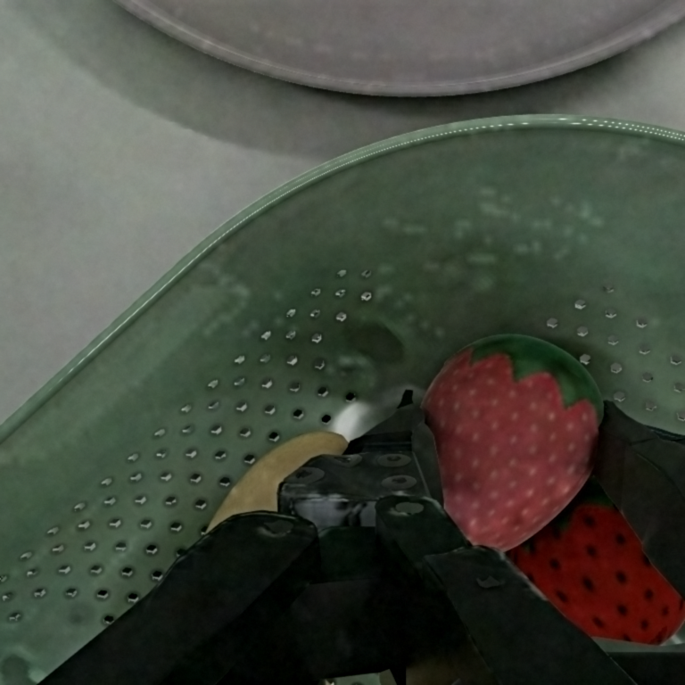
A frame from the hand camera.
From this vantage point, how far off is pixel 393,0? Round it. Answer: The depth is 22 cm.
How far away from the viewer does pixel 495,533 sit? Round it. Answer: Estimated at 17 cm.
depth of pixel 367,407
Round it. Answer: Roughly 22 cm from the viewpoint.
